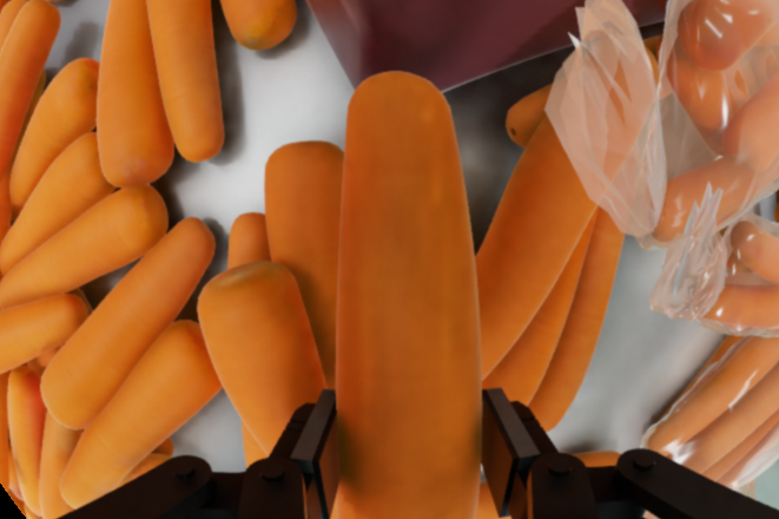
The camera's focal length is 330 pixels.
- I need to line up with the orange carrot at (249, 333). How far sideways (cm)?
= 5.4 left
- Along the gripper's pointing direction, how far is the fingertip plane from the orange carrot at (249, 333) (cm)? Digits only.
= 1.0
- Left or right of the gripper: the carrot at (112, 453)?
= left
- Given the wrist camera frame, should the end effector be moved up or down to point directly at the orange carrot at (249, 333)?
= up
- To line the tool tip up with the carrot at (112, 453), do you move up or down in the image?
= down
- How far forward is the carrot at (112, 453), measured from the fingertips along where the gripper points (cm)? Digits only.
= 1.4
